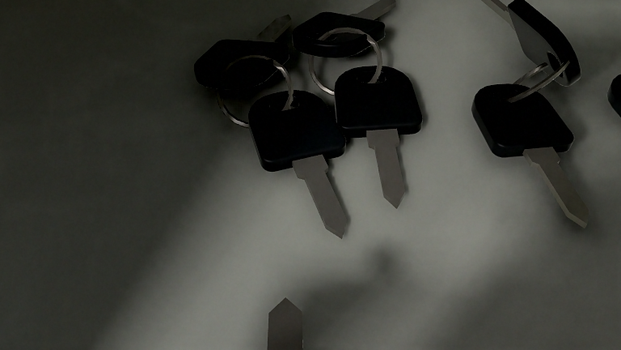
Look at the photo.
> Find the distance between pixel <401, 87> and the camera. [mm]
205 mm
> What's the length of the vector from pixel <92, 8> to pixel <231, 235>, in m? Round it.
0.11 m
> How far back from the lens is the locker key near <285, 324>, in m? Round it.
0.11 m
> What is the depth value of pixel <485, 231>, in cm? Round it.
18 cm
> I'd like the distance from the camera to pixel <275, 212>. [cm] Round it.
18 cm
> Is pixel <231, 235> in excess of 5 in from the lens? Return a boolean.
true
